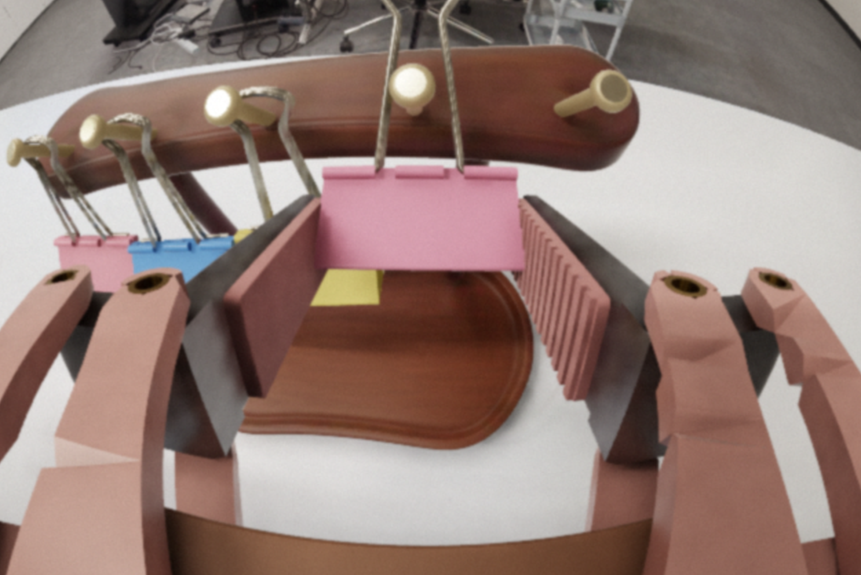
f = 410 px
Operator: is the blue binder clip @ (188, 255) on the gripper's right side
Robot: No.
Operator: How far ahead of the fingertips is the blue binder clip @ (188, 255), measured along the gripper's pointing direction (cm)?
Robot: Approximately 1.9 centimetres.
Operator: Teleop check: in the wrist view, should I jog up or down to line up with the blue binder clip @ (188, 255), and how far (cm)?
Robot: 1.7 centimetres down.
